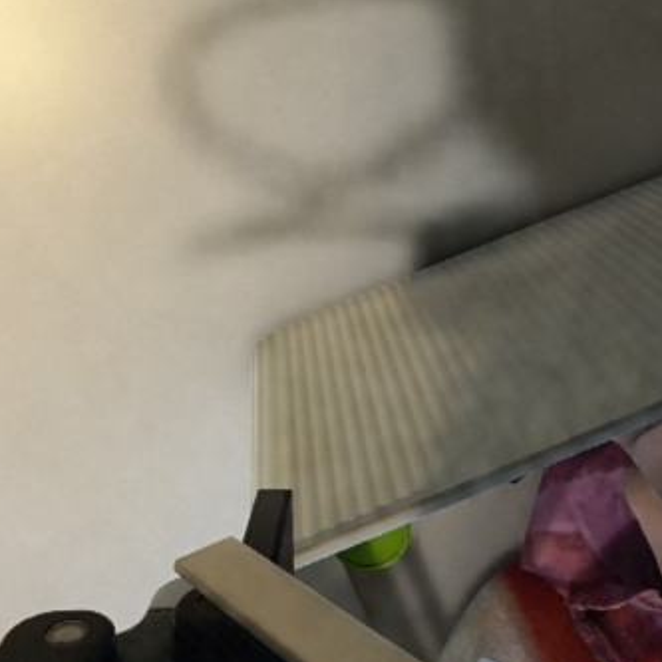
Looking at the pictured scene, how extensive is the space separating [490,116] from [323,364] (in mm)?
136

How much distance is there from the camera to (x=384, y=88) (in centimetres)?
34.3

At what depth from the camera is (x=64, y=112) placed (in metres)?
0.333

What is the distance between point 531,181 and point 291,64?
122mm

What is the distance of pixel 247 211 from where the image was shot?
35.6 cm

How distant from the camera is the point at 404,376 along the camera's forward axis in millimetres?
297

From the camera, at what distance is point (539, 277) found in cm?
32.3

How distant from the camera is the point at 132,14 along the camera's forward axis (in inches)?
12.68

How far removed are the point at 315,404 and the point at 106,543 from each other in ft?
0.566

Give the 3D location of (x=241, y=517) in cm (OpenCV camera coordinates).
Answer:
(-4.6, 9.8, 41.5)

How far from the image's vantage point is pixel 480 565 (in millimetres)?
440

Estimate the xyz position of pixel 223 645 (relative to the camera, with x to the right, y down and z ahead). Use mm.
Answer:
(-13, 40, 100)

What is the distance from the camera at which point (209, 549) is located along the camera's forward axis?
10.8cm

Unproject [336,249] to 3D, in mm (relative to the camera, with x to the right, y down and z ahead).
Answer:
(3, -38, 367)

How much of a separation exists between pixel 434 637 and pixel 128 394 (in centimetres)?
22.8

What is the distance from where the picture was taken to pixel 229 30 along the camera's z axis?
1.076 feet
